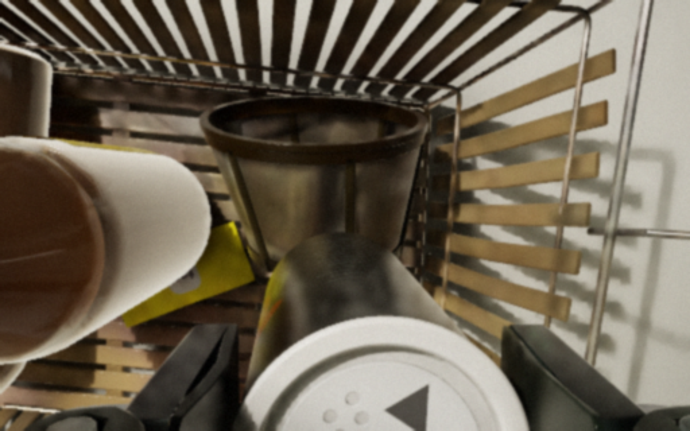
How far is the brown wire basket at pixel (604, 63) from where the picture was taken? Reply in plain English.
The image puts the brown wire basket at pixel (604, 63) at a depth of 209 mm.
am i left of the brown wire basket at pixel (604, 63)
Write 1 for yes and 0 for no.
1
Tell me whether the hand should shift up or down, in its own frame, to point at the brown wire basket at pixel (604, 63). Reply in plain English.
In the end effector's frame, pointing straight at the brown wire basket at pixel (604, 63) requires the gripper to move up.
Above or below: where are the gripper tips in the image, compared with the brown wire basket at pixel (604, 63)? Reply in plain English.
The gripper tips appear below the brown wire basket at pixel (604, 63) in the image.
